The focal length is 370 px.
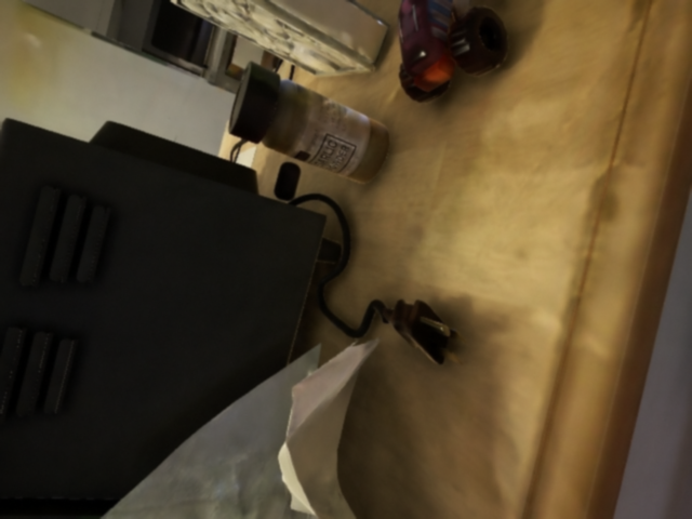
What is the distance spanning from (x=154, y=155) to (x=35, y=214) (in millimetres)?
107

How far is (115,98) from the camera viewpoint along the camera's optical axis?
1520mm

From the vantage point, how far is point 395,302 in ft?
0.714

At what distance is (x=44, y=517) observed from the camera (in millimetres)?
210

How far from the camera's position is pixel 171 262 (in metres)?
0.227

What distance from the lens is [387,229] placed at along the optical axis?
0.789 ft

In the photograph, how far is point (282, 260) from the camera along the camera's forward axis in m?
0.259

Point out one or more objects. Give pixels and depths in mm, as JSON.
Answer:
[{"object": "power plug", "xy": [410, 317], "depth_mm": 168}, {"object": "toy monster truck", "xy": [475, 50], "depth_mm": 172}, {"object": "spice jar", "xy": [303, 137], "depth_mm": 235}]

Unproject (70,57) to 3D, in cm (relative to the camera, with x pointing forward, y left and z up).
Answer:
(144.3, 106.5, 78.1)

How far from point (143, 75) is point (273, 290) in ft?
5.653

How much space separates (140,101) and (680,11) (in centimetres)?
183.2

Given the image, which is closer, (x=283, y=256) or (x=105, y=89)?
(x=283, y=256)

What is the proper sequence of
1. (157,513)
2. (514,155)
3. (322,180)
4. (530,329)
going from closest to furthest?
1. (530,329)
2. (514,155)
3. (157,513)
4. (322,180)

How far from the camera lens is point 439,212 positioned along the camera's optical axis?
20.2cm

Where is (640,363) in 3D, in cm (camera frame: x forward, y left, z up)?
(12.0, -9.5, -3.4)

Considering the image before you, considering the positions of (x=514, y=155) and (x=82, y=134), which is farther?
(x=82, y=134)

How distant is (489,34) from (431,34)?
2.9 cm

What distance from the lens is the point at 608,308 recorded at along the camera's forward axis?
124 millimetres
